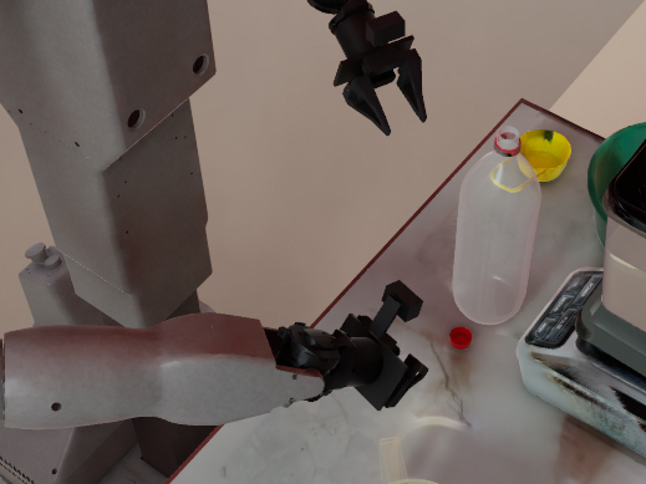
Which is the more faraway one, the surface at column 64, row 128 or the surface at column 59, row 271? the surface at column 59, row 271
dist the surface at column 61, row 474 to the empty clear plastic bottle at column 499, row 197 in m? about 1.11 metres
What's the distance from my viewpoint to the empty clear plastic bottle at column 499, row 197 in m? about 1.43 metres
